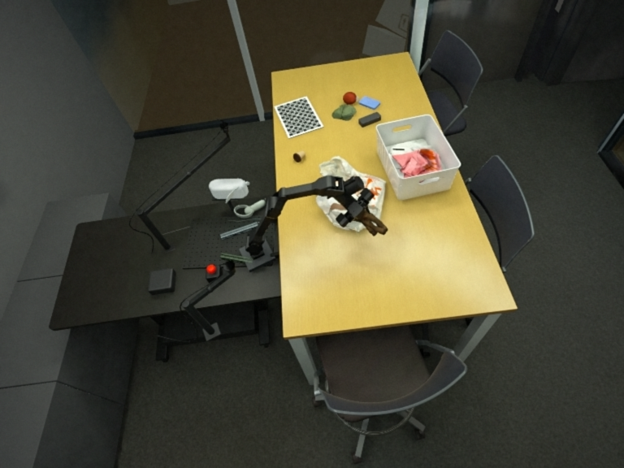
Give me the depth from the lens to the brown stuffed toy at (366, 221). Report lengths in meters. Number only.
1.57
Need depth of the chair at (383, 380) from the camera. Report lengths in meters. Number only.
1.58
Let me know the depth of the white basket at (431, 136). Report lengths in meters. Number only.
1.92
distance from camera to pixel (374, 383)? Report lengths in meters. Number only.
1.58
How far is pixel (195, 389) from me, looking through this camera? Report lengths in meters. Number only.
2.41
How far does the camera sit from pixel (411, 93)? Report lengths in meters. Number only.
2.26
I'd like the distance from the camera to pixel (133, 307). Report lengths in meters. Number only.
1.79
